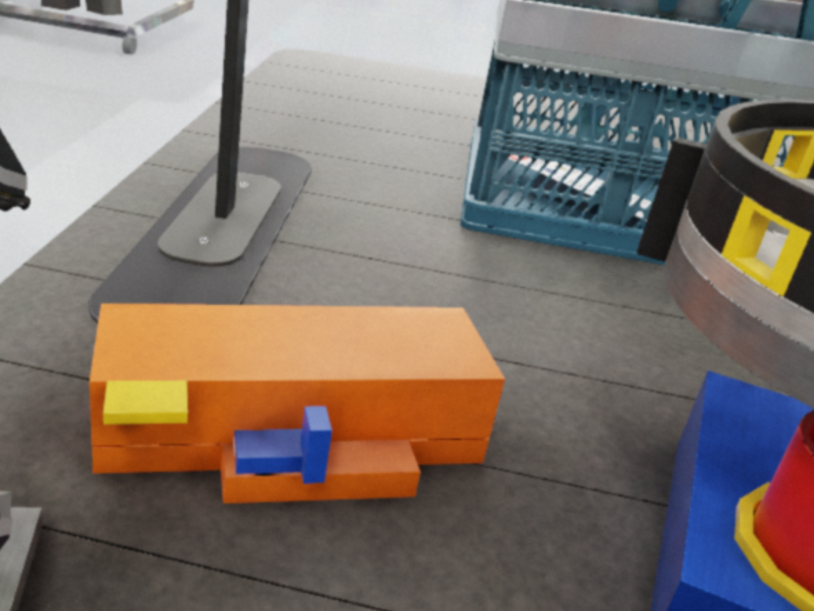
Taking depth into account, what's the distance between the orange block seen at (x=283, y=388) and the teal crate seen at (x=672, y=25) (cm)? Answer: 32.6
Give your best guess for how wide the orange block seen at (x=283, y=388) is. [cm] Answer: 8.1
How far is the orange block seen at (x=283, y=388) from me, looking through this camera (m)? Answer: 0.302
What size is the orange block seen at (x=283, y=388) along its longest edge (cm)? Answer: 15.6
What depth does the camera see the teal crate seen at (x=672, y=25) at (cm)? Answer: 46.3
